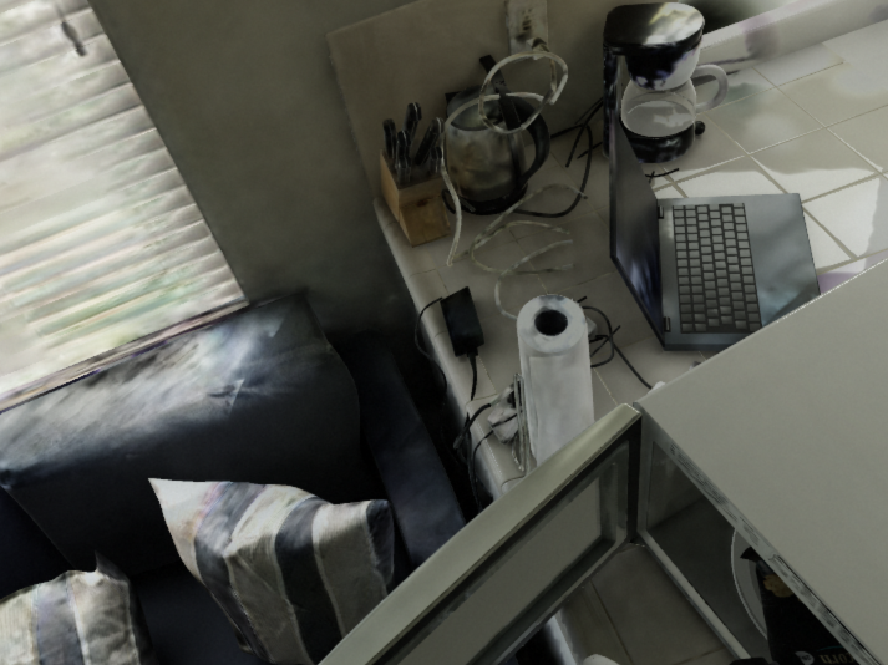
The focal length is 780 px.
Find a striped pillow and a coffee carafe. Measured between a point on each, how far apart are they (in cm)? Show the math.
Striped pillow: pixel (290, 542), depth ≈ 128.7 cm
Coffee carafe: pixel (674, 113), depth ≈ 140.2 cm
Difference in the image plane ≈ 99.7 cm
Depth difference = 140.2 − 128.7 = 11.5 cm
Straight-line distance = √(difference in the image plane² + depth difference²) = √(99.7² + 11.5²) = 100.4 cm
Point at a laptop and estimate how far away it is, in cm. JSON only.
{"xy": [713, 283], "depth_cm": 125.3}
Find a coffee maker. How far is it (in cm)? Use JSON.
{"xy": [635, 29], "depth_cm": 133.7}
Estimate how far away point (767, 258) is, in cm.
126.3
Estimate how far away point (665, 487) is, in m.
0.931
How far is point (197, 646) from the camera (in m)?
1.599
